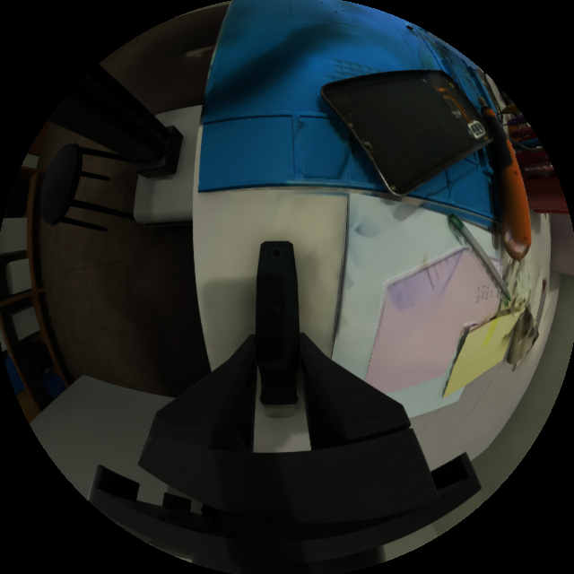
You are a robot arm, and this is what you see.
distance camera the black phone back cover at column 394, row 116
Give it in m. 0.084 metres.
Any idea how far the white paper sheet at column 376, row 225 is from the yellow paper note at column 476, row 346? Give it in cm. 16.7 centimetres.
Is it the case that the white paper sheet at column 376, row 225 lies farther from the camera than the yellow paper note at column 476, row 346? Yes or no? No.
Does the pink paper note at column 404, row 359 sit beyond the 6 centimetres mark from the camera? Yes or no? Yes.
